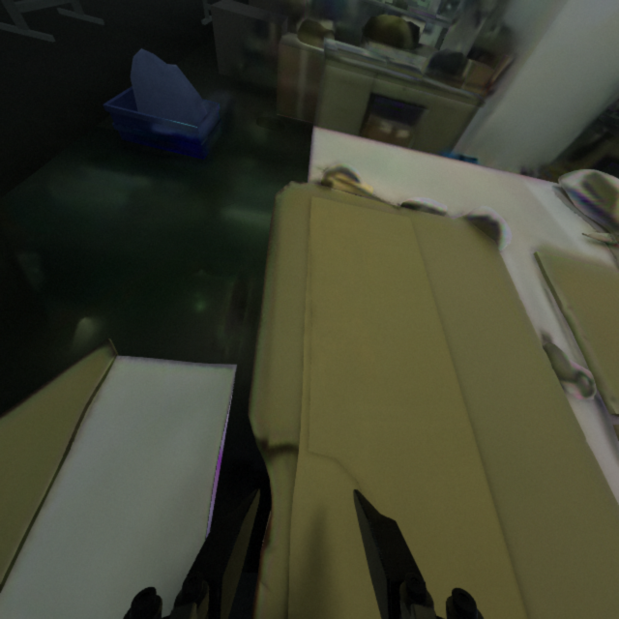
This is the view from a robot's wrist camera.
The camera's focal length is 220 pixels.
the surface at column 162, row 464 depth (from camera) (m) = 0.25
depth reading for the surface at column 470, row 248 (m) = 0.39
closer one (the surface at column 469, row 257, the surface at column 580, row 370) = surface at column 580, row 370
